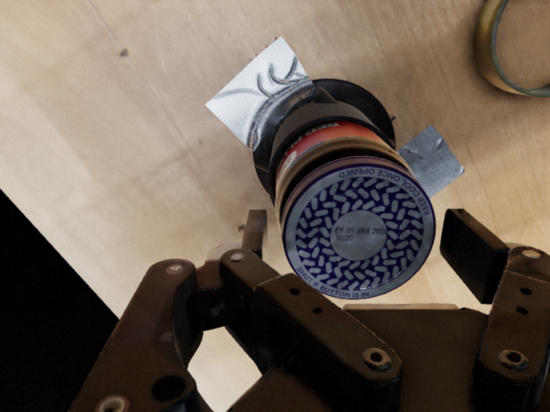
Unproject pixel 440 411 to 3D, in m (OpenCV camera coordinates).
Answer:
(0.031, 0.038, 0.070)

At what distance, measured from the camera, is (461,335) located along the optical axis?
0.088m

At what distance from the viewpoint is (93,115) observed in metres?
0.274

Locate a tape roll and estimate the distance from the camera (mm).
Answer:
(488, 62), 242 mm

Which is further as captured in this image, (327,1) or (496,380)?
(327,1)

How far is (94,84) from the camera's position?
26.6 cm

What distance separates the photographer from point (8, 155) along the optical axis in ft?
0.941

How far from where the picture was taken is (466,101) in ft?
0.876

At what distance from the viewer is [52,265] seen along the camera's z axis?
22.77 inches

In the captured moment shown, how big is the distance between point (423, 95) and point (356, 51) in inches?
2.27

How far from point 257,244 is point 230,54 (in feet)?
0.573

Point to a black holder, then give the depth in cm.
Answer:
(349, 101), 25.9 cm

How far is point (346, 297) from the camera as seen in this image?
169 mm

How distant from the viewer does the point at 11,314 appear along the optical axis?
49.1 centimetres

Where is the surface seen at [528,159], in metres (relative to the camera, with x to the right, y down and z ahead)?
(0.191, -0.035, 0.283)

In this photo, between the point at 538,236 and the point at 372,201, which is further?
the point at 538,236

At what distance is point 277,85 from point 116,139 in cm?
12.7

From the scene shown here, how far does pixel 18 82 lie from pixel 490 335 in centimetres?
31.6
